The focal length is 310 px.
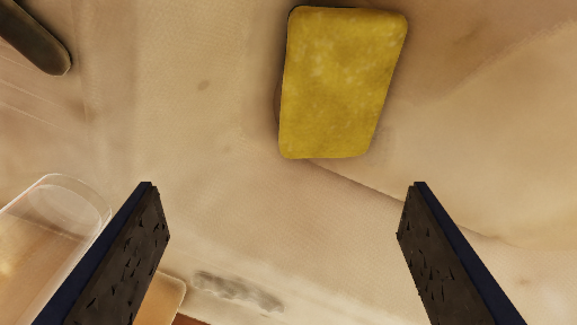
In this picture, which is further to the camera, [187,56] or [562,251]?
[562,251]

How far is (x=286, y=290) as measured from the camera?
27.0 centimetres

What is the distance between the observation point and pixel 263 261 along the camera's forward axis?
0.257 metres

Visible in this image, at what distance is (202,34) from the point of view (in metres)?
0.172

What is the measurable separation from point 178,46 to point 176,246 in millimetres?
165

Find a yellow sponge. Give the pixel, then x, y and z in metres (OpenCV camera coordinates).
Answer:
(339, 64), at (0.034, -0.065, 0.208)

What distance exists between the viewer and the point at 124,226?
9.1 centimetres

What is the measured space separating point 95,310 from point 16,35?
136 millimetres

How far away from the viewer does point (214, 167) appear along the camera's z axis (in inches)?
10.41

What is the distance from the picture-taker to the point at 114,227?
3.54 inches

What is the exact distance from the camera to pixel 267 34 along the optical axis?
20.9 cm

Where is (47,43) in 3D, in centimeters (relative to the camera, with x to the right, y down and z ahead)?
(-10.8, -5.3, 14.1)

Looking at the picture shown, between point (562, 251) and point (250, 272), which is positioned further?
point (562, 251)

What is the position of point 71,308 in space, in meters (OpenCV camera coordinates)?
(-0.048, 0.032, 0.069)

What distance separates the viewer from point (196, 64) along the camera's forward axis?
18.5cm

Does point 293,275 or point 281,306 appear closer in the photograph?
point 293,275

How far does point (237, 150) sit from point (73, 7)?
156 mm

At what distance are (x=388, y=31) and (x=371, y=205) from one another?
6.42 inches
